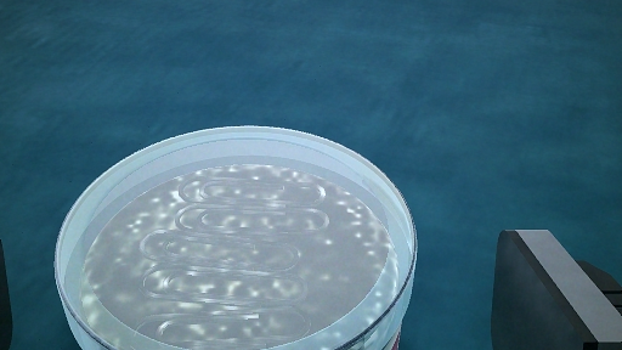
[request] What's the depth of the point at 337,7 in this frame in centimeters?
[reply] 27.2 cm, roughly.
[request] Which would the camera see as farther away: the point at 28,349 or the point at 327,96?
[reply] The point at 327,96, it's more distant.
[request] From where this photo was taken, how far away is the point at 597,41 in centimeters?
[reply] Roughly 25.3 cm.
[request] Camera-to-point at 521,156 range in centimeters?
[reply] Maybe 20.3 cm.
